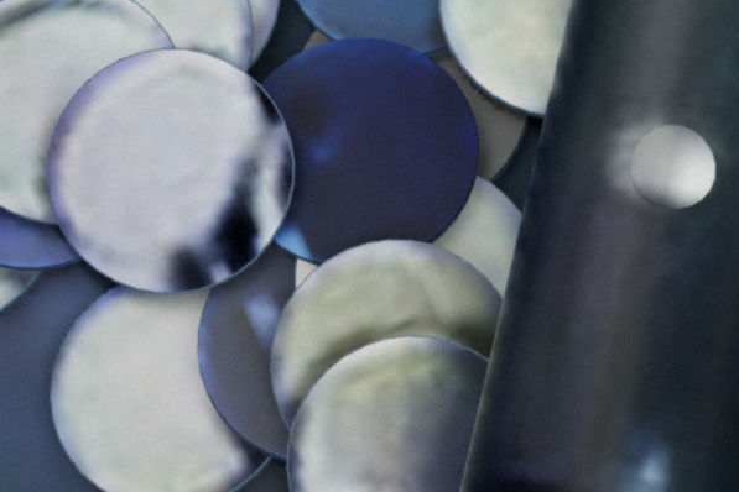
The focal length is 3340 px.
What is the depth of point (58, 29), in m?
0.562
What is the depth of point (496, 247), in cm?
56.0
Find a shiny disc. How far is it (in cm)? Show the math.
Location: (204, 135)
Edge pixels: (47, 171), (294, 171)
Size in pixels = 294 − 47 = 247 px
Real size ≈ 4.1 cm
Distance from the camera = focal length × real size / size in pixels = 3340 × 4.1 / 247 = 55.4 cm
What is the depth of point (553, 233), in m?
0.512
